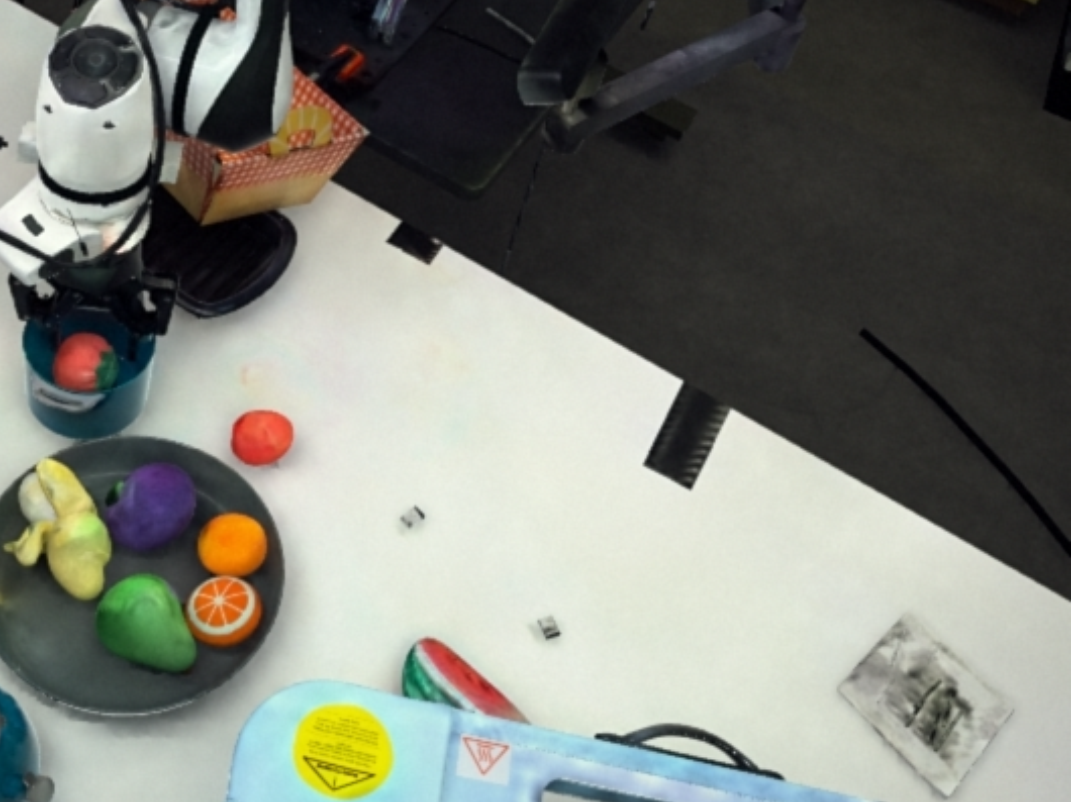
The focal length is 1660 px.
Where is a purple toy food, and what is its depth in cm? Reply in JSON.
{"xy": [134, 502], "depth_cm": 135.3}
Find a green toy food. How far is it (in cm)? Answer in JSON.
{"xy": [144, 617], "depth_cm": 128.4}
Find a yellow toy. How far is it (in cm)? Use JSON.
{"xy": [59, 497], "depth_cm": 133.1}
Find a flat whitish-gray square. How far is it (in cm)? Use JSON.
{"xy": [944, 718], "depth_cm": 141.5}
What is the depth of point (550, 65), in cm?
110.6
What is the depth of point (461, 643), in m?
1.388
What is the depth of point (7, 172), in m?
1.638
